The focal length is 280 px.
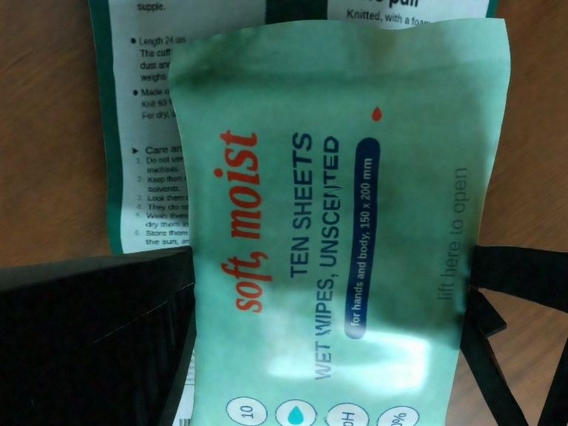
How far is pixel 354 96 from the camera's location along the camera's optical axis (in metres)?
0.063

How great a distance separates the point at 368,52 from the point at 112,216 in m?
0.098

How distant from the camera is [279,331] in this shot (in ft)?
0.241

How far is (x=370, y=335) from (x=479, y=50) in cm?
7.3

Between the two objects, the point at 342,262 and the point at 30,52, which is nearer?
the point at 342,262

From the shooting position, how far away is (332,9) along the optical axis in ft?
0.297

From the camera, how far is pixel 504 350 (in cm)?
14.8

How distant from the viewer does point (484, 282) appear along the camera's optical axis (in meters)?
0.066

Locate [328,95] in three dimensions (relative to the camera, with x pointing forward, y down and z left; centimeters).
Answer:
(6.4, -2.7, -1.0)

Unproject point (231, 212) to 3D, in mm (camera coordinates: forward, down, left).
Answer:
(64, 0, 12)

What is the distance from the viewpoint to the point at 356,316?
0.070m

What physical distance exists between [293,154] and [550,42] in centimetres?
13.7

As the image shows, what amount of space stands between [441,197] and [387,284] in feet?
0.079

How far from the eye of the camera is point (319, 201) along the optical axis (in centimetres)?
6.2

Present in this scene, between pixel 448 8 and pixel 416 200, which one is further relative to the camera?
pixel 448 8

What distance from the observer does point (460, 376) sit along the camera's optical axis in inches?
5.83

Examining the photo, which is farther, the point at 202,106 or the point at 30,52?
the point at 30,52
